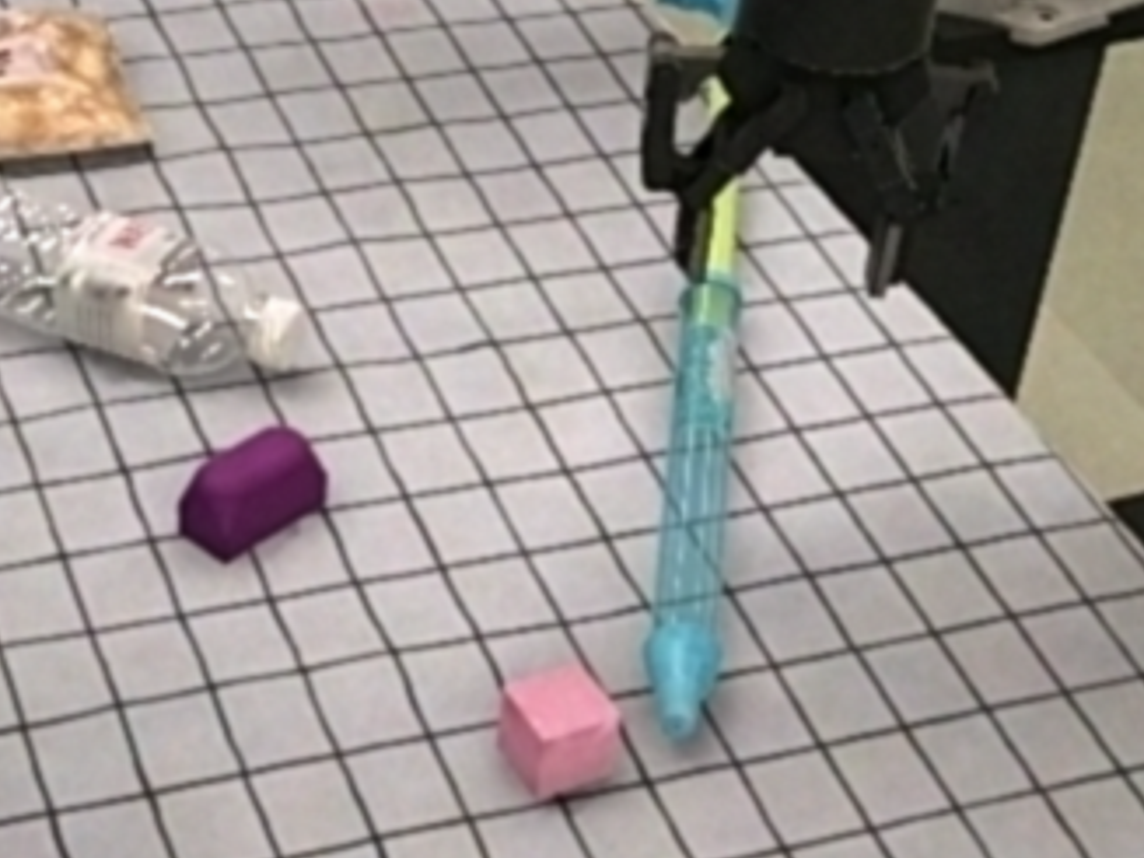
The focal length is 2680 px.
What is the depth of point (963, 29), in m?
1.51
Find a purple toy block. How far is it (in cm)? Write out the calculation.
Pixel: (229, 506)
Opposite edges: (179, 535), (314, 452)
Apparent size = sqrt((314 - 179)^2 + (535 - 452)^2) = 158 px
True size ≈ 6.8 cm
Depth = focal length * true size / apparent size = 2680 * 6.8 / 158 = 115.3 cm
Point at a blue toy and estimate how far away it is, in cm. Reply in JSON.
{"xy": [683, 646], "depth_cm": 108.0}
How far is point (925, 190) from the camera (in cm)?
106.8
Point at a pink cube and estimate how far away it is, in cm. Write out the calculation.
Pixel: (547, 733)
Opposite edges: (541, 676), (577, 783)
Apparent size = sqrt((577 - 541)^2 + (783 - 676)^2) = 113 px
True size ≈ 4.4 cm
Depth = focal length * true size / apparent size = 2680 * 4.4 / 113 = 104.4 cm
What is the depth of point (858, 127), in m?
1.03
